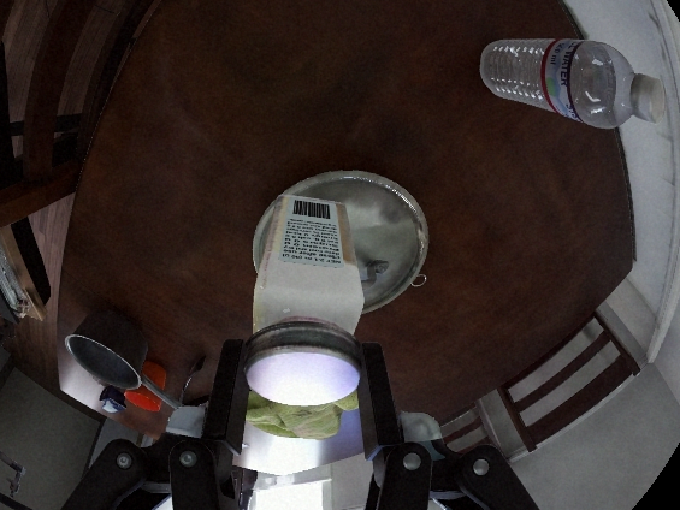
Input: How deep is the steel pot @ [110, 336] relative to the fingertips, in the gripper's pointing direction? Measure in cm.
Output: roughly 16.1 cm
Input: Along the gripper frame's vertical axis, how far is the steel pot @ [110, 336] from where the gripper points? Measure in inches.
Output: 9.5 in down
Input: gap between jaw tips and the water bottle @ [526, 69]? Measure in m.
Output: roughly 0.255 m
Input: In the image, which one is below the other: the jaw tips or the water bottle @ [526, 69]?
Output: the jaw tips
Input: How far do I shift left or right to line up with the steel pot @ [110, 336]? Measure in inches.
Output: 12.3 in left
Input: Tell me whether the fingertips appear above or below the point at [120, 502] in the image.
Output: above
